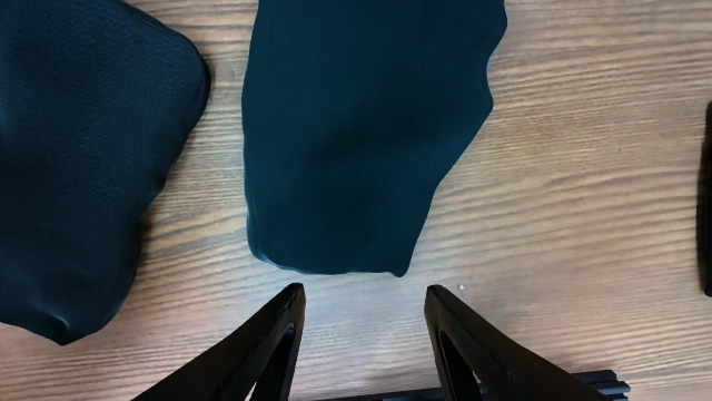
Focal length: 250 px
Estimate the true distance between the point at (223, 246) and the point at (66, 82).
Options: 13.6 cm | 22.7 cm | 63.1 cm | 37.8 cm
13.6 cm
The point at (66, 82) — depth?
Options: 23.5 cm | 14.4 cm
14.4 cm
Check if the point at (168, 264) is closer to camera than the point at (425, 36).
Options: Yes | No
No
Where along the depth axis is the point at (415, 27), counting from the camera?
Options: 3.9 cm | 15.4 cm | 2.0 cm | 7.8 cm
15.4 cm
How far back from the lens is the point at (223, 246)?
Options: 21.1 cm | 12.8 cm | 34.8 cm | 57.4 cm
21.1 cm
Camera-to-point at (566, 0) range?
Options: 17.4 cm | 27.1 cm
17.4 cm
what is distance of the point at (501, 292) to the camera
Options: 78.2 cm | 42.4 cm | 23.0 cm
23.0 cm
